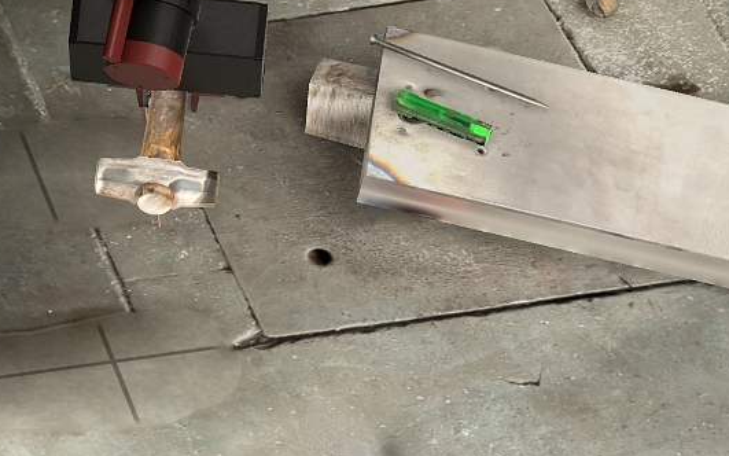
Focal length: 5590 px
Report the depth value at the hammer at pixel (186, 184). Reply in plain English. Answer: Close to 406cm.
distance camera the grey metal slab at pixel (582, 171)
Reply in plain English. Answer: The depth is 442cm.
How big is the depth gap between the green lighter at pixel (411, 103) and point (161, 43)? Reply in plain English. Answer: Something like 58cm.
